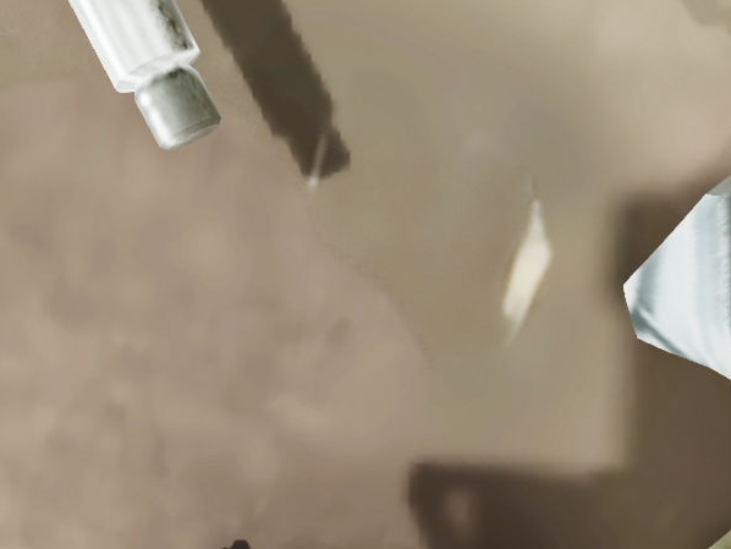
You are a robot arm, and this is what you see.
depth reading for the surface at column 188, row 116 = 10.9 cm.
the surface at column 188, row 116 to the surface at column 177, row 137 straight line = 0.4 cm.
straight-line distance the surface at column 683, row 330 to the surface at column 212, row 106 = 9.8 cm.
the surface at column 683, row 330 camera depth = 12.5 cm.
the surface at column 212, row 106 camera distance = 11.2 cm.
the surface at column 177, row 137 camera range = 11.0 cm.
